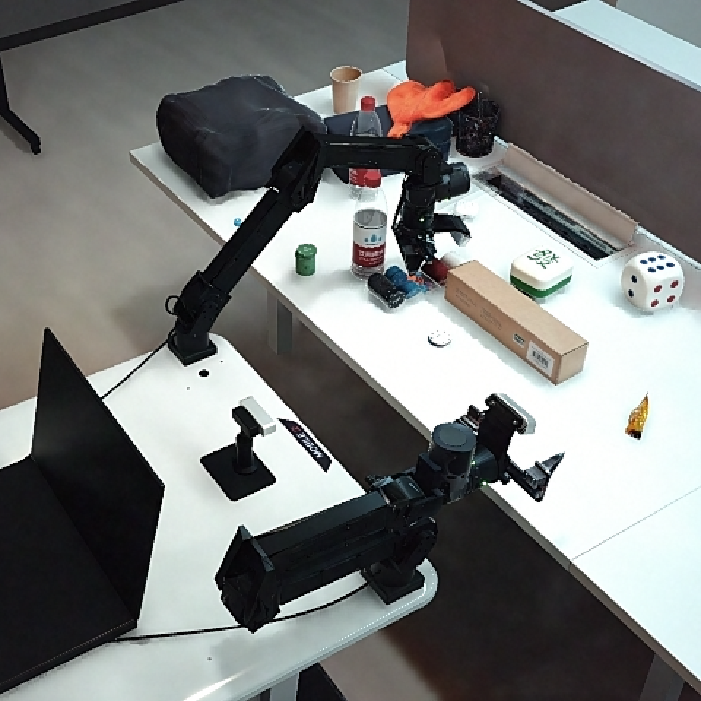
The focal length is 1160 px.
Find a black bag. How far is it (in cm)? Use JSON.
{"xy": [240, 130], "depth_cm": 237.9}
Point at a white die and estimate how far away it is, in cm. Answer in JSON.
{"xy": [644, 288], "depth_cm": 209.3}
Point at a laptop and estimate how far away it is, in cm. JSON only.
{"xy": [76, 539], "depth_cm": 172.9}
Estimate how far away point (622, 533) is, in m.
1.74
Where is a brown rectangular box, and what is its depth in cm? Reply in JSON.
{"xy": [557, 361], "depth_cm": 196.0}
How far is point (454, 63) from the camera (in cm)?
261.5
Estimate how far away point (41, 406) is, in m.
1.79
